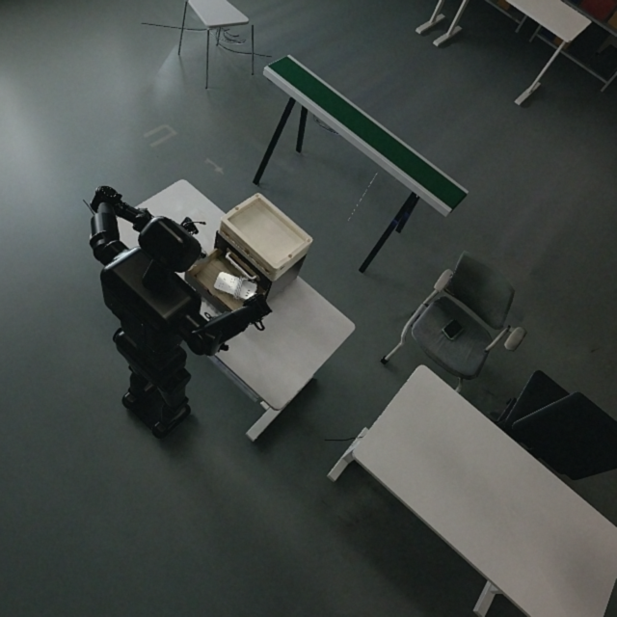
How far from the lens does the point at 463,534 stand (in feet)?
6.854

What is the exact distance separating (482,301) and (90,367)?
224.7cm

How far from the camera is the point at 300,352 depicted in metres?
2.315

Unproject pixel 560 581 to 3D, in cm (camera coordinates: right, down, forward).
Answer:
(105.0, 113.8, 209.4)

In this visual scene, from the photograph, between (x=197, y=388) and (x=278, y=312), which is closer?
(x=278, y=312)

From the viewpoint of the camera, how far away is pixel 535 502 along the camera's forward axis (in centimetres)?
224.0

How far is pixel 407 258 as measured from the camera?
3.762m

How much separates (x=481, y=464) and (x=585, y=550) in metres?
0.559

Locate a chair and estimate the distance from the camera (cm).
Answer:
(462, 353), 290.4 cm

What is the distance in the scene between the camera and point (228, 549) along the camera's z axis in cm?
251.6

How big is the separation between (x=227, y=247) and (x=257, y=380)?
0.620 meters

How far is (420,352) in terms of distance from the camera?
133.16 inches

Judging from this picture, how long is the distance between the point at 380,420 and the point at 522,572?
82.8cm

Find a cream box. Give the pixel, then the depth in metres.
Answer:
(279, 240), 2.237 metres

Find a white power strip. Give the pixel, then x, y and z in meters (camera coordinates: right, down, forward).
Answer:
(224,282), at (-0.391, -0.118, 2.330)

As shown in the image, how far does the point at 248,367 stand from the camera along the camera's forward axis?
2215 millimetres

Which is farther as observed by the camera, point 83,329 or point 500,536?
point 83,329

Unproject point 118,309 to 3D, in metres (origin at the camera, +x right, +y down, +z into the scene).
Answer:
(-0.641, 0.005, 1.693)

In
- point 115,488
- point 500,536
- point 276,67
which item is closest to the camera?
point 500,536

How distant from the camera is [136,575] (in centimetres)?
236.8
